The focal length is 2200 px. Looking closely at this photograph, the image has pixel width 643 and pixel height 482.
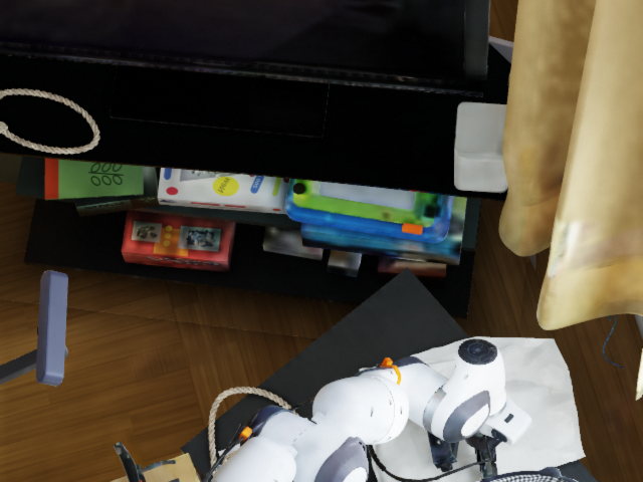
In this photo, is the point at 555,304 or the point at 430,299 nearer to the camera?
the point at 555,304

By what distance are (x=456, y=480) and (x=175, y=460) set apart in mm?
560

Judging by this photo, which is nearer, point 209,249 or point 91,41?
point 91,41

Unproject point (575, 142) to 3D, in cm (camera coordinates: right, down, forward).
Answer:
(34.3, -13.4, 298.2)

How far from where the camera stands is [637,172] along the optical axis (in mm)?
3158

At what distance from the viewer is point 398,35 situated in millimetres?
3891

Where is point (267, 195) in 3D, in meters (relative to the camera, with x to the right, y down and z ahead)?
(-0.105, -0.090, 4.315)

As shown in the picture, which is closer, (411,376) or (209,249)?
(411,376)

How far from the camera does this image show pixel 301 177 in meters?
4.152

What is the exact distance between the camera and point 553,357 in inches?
161.93

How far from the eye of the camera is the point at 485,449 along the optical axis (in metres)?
3.893

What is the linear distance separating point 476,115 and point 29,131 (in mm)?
871

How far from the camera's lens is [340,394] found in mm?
3462

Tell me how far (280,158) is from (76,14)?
0.484 m

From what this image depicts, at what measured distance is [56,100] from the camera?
13.827 ft

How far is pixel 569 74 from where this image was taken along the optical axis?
10.260 ft

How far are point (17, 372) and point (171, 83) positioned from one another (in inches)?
40.22

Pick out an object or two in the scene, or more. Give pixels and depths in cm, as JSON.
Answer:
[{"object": "beige rope", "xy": [229, 393], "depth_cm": 410.6}, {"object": "blue game box", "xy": [413, 252], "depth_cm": 430.8}]
